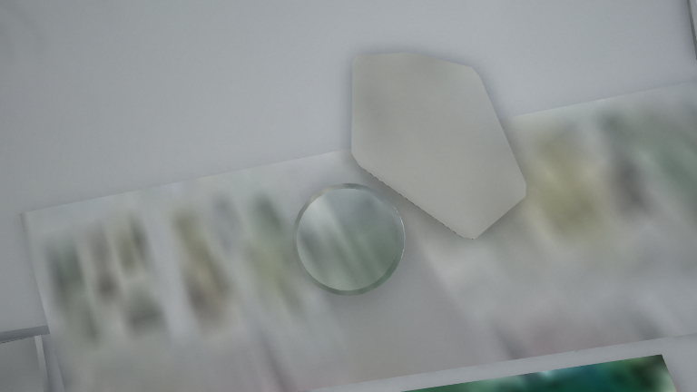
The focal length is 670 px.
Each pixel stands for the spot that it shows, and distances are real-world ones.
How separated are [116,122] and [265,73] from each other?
0.09 m

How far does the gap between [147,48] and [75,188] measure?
8.9 centimetres

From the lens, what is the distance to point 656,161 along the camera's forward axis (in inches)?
13.66

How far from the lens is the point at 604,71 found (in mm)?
355

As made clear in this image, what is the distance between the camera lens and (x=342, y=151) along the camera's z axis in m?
0.36

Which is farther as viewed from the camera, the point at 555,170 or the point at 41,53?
the point at 41,53

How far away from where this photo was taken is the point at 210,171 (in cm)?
37.1

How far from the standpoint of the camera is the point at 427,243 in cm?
35.6

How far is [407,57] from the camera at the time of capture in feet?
1.17

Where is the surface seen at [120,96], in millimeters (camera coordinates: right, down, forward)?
(-129, -56, 379)

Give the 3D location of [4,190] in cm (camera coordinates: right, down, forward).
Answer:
(-19.6, -0.3, 38.2)

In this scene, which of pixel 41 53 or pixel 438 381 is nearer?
pixel 438 381

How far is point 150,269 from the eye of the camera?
369 millimetres

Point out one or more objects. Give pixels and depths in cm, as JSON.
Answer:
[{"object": "pale pentagonal slab", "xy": [436, 152], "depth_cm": 35.2}, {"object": "small glass jar", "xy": [336, 249], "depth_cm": 32.1}]

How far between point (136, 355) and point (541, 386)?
0.711ft

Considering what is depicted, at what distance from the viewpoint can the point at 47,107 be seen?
1.254 ft

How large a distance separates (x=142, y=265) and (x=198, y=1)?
15.1 centimetres
